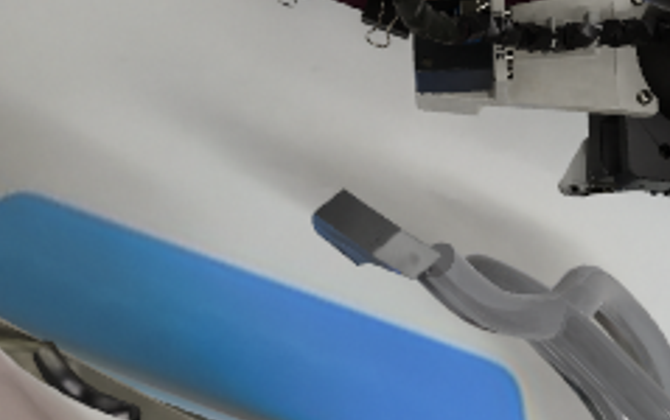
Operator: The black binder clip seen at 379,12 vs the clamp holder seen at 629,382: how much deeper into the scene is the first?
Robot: 9.5 inches
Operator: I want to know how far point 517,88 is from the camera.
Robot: 26.6 inches
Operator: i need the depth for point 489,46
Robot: 25.8 inches
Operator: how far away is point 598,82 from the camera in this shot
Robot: 26.4 inches
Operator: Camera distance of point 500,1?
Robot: 26.0 inches
